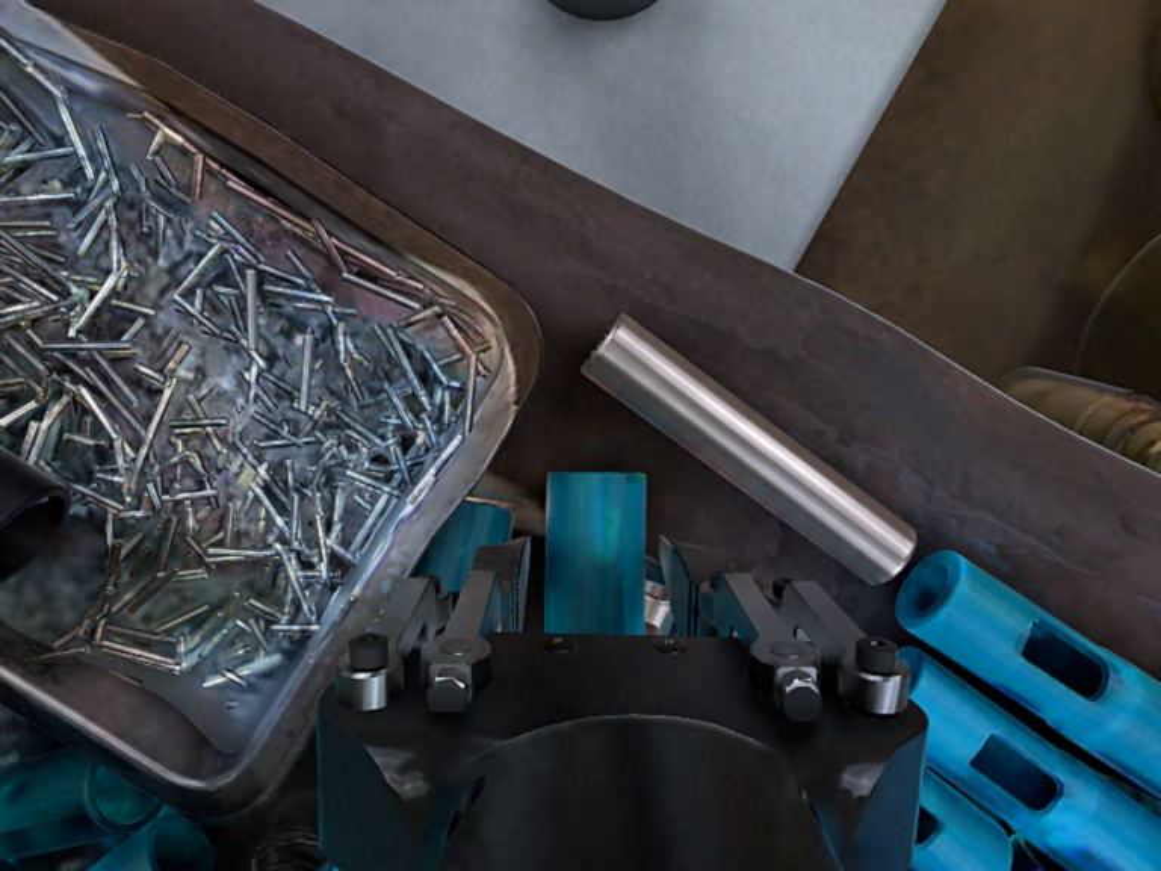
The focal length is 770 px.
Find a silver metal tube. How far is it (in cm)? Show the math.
Location: (684, 384)
Opposite edges: (600, 341), (904, 566)
Apparent size = sqrt((904 - 600)^2 + (566 - 341)^2) = 378 px
Actual size: about 11.0 cm
Depth = focal length * actual size / apparent size = 770 * 11.0 / 378 = 22.4 cm
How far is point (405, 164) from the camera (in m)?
0.240
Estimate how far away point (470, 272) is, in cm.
20.3
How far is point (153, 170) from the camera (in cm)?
21.9
